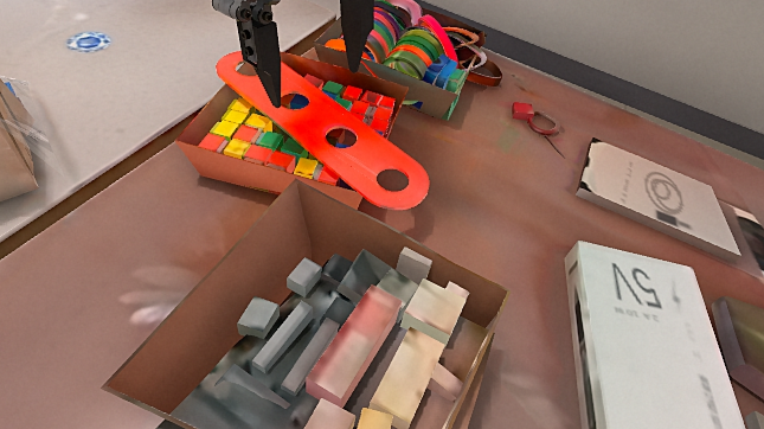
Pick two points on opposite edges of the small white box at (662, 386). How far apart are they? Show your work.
True size ≈ 9.0 cm
Opposite edges: (578, 395), (729, 379)
Apparent size = sqrt((729 - 578)^2 + (395 - 379)^2) = 152 px
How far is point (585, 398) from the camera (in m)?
0.28
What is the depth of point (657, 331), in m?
0.30
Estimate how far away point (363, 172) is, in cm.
32.6
